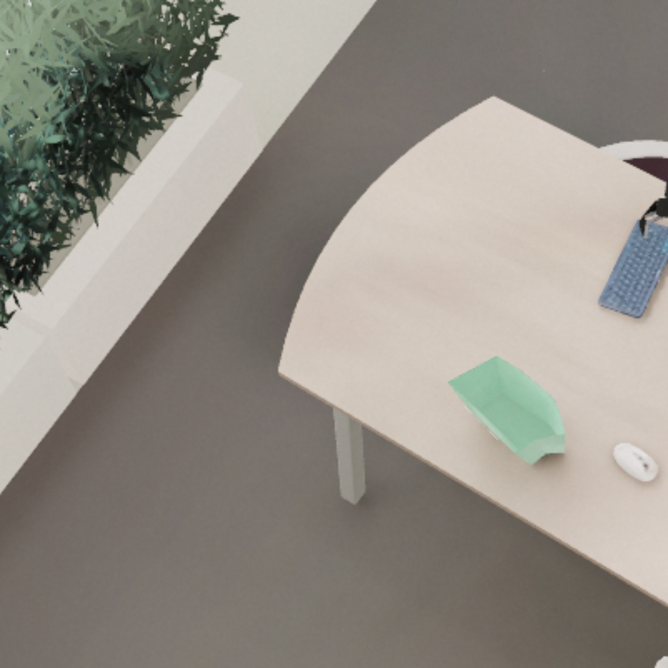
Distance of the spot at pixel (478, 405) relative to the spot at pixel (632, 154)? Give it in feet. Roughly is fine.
about 3 feet
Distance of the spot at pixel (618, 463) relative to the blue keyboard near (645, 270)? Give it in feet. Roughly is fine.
about 2 feet
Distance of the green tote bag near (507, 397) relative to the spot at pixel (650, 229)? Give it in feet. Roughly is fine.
about 2 feet
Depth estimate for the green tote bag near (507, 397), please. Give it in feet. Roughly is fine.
about 14 feet
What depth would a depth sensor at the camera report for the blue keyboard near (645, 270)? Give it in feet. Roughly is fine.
about 14 feet
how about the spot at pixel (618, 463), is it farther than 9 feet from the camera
yes
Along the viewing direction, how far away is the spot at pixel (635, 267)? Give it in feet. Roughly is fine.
about 15 feet
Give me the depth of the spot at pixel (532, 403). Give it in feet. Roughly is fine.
about 14 feet
